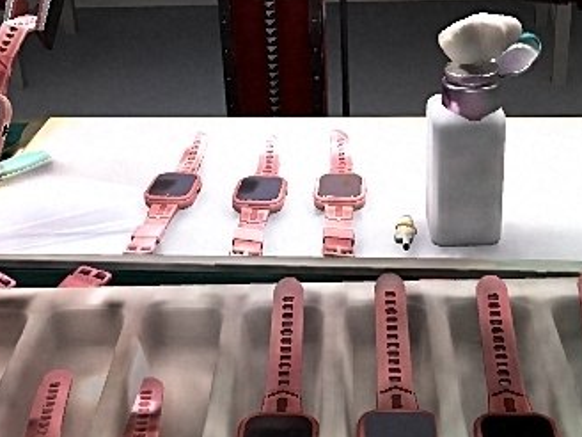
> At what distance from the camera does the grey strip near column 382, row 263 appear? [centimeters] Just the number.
76.7
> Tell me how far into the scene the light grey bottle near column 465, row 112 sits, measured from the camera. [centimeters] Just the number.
75.7
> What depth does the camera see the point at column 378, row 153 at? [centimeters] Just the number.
96.9
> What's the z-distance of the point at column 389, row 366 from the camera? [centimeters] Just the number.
60.0
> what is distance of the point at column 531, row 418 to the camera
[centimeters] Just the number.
55.0
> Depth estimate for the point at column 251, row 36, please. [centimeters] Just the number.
141.1
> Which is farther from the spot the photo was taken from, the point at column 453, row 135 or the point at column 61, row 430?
point at column 453, row 135
